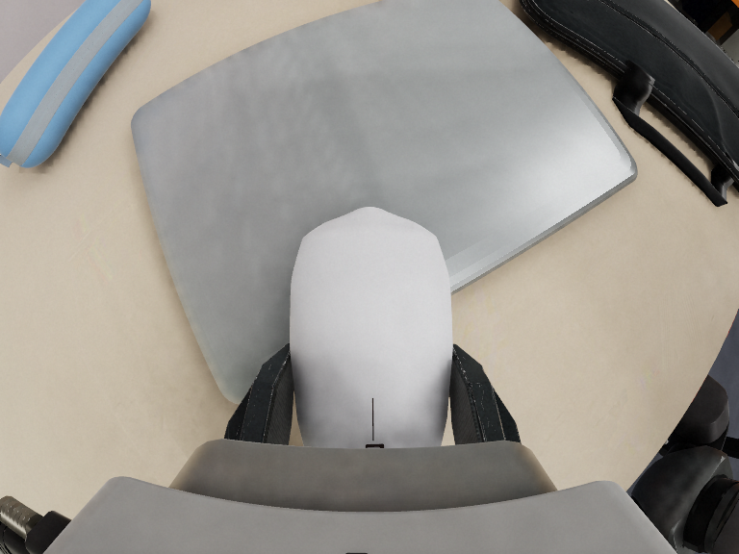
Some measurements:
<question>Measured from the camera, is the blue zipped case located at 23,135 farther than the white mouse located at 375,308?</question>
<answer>Yep</answer>
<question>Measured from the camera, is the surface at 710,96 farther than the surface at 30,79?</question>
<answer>Yep</answer>
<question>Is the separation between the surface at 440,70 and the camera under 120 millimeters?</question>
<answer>Nope</answer>
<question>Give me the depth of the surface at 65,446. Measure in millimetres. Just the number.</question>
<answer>170</answer>
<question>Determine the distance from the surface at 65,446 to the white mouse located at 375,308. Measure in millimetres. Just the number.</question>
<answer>267</answer>
